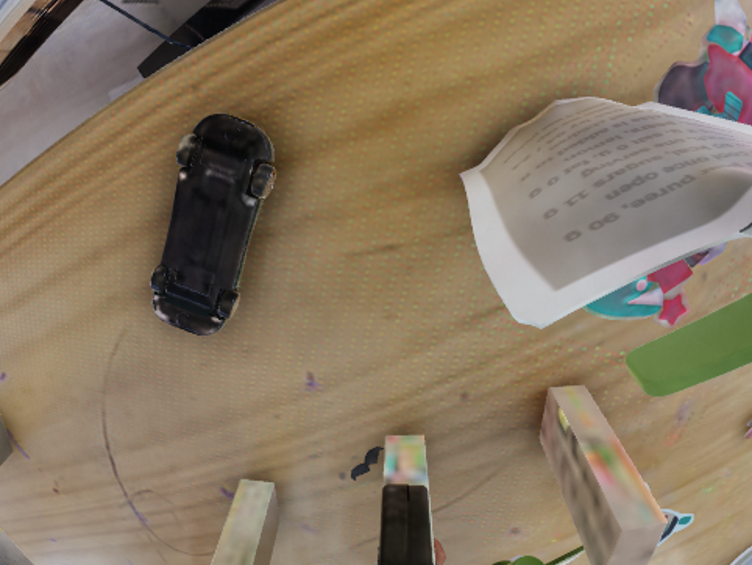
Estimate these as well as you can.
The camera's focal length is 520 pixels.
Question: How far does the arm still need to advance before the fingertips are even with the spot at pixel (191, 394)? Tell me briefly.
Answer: That'd be 59 mm.

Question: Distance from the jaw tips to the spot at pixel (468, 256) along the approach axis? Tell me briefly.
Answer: Roughly 59 mm ahead of the tips.

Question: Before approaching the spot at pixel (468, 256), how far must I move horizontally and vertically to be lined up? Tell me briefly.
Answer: Just 22 mm to the right and 53 mm up.

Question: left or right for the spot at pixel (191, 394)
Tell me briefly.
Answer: Pretty sure it's left.

